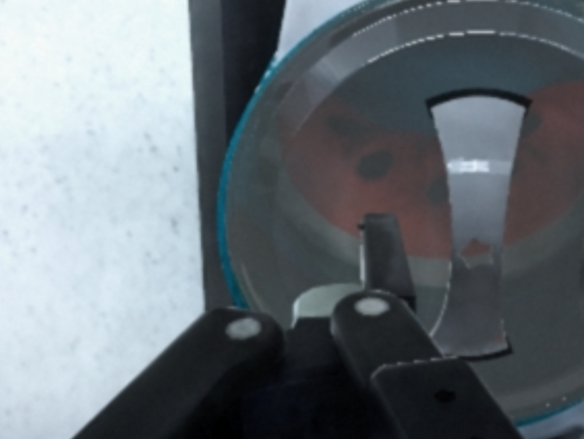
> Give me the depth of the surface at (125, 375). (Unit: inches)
Depth: 12.4 in.
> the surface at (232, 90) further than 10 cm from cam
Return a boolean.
true
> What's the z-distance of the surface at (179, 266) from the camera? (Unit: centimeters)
Depth: 30.0 cm.
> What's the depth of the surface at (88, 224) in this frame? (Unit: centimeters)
I'd estimate 29.5 cm.
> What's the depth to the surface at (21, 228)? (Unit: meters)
0.296 m from the camera.
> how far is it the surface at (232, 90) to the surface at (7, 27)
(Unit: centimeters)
I get 7.4 cm.
